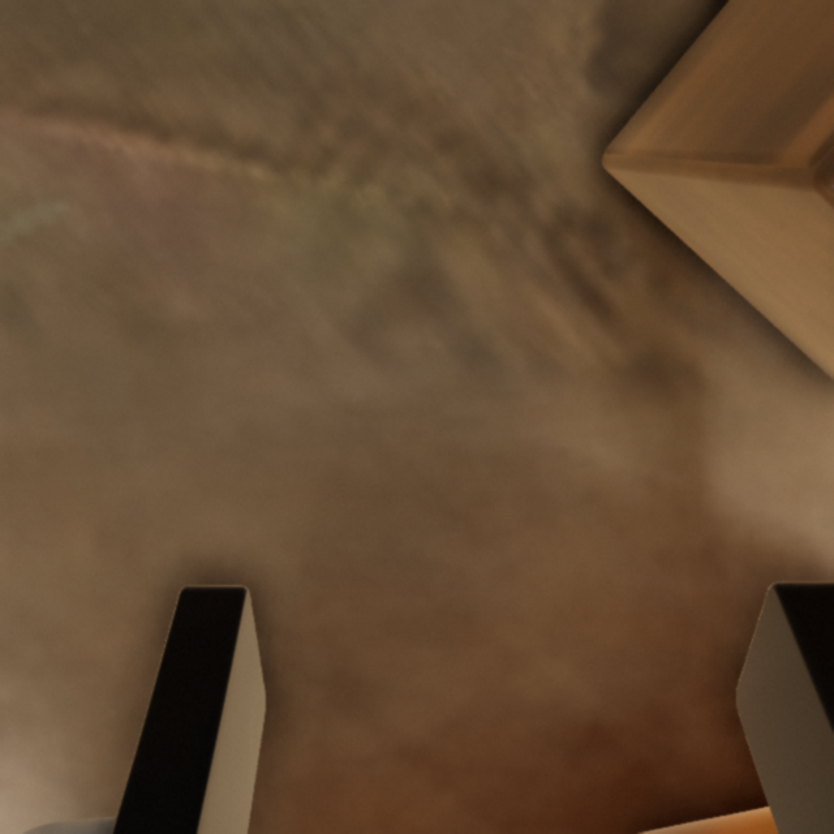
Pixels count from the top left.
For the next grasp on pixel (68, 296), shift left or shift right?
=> left
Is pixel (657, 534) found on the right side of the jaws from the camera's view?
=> yes
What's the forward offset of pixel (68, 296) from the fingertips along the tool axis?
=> 0.020 metres
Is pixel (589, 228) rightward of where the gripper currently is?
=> yes
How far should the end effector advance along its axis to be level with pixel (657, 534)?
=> 0.014 metres
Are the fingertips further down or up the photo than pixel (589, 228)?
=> down
